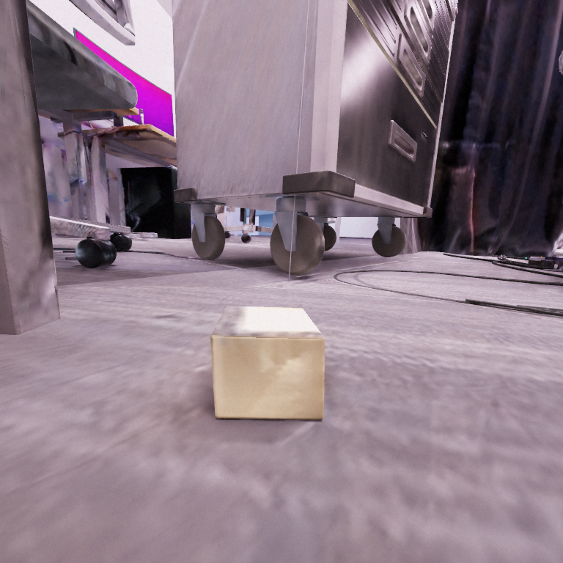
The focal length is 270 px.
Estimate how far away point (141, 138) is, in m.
1.774
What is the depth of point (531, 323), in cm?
31.0
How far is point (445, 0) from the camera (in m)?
0.756
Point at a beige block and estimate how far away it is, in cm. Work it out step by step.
Position in the image: (249, 377)
Endpoints: (212, 362), (324, 362)
Size in the image = 324 - 212 = 112 px
Physical size: about 5.5 cm
Depth = focal length * physical size / size in the image = 270 * 5.5 / 112 = 13.3 cm
